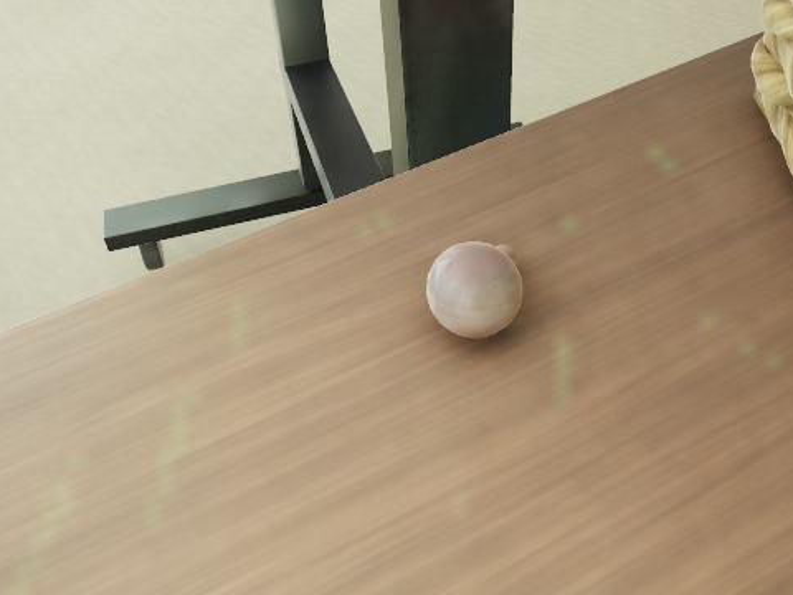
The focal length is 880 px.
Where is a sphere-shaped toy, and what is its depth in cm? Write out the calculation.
Location: (476, 296)
Endpoints: (426, 290), (521, 290)
Apparent size = 521 - 426 = 95 px
True size ≈ 3.4 cm
Distance from the camera = focal length × true size / apparent size = 880 × 3.4 / 95 = 31.5 cm
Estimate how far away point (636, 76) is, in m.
1.64
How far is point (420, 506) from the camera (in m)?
0.28
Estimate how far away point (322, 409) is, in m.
0.31
